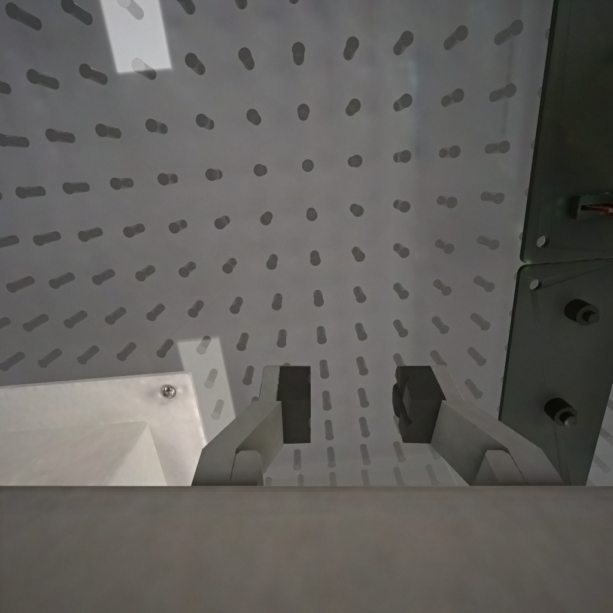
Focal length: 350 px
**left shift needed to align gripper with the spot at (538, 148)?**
no

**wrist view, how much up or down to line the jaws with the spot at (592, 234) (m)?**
up: 0.017

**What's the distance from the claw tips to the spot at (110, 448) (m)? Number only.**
0.173

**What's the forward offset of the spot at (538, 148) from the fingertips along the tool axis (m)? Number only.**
0.102

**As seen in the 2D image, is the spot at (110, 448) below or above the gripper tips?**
below

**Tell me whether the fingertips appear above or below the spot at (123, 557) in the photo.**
above

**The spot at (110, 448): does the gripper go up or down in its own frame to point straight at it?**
down

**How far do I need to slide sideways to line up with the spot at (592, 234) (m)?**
right: 0.141

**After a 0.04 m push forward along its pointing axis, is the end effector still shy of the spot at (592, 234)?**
yes

